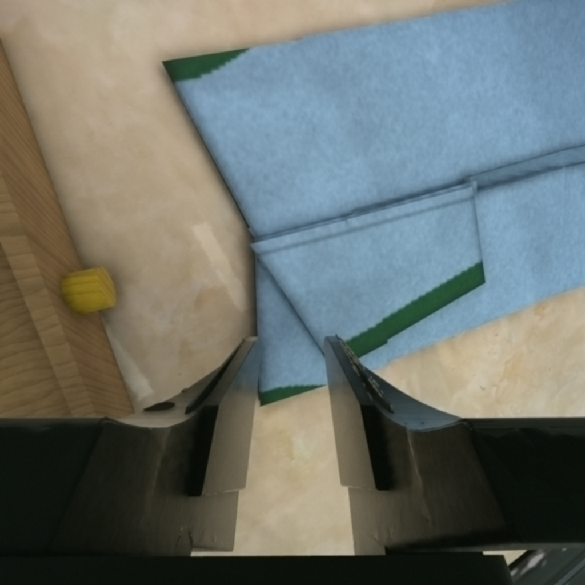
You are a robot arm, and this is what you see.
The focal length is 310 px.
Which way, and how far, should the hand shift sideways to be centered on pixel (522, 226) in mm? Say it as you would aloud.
One hundred forty-seven millimetres to the right
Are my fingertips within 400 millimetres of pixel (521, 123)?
Yes
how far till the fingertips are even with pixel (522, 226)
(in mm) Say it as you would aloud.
Eighty-one millimetres
